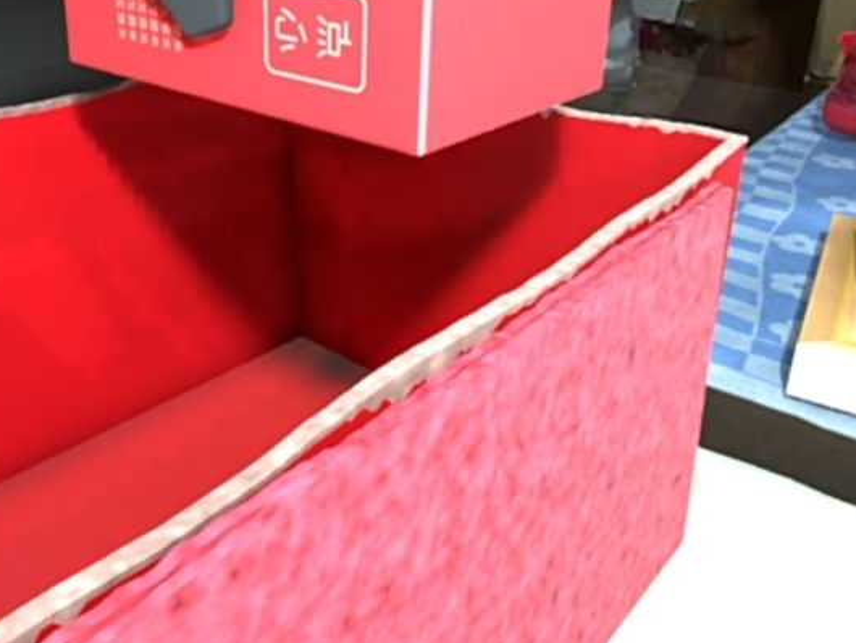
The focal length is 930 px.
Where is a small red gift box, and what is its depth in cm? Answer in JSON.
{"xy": [318, 23], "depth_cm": 19.0}
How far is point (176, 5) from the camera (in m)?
0.21
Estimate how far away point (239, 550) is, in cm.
11.0
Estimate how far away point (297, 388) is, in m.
0.36
